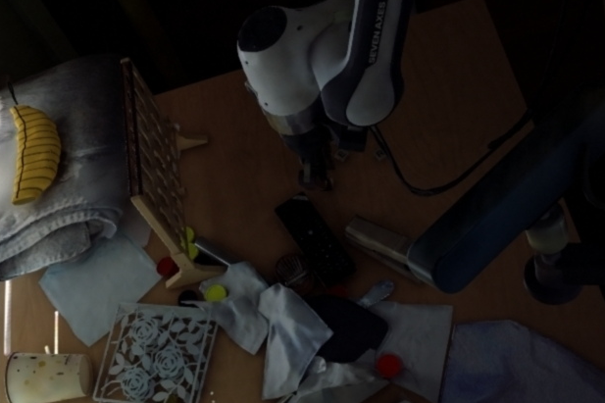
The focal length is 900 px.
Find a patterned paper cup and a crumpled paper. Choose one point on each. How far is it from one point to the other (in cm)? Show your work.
Patterned paper cup: at (32, 375), depth ≈ 131.1 cm
Crumpled paper: at (243, 283), depth ≈ 133.5 cm
Difference in the image plane ≈ 33.4 cm
Depth difference = 133.5 - 131.1 = 2.4 cm
Distance = √(difference in the image plane² + depth difference²) = √(33.4² + 2.4²) = 33.5 cm
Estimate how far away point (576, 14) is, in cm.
234.5
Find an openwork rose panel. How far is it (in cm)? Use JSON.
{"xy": [187, 398], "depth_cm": 128.9}
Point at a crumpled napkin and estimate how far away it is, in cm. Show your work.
Location: (296, 338)
Edge pixels: (294, 292), (298, 385)
Size in the image = √((298 - 294)² + (385 - 292)²) = 93 px
True size ≈ 13.0 cm
Depth = focal length × true size / size in the image = 900 × 13.0 / 93 = 125.8 cm
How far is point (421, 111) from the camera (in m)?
1.435
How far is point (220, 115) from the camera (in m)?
1.553
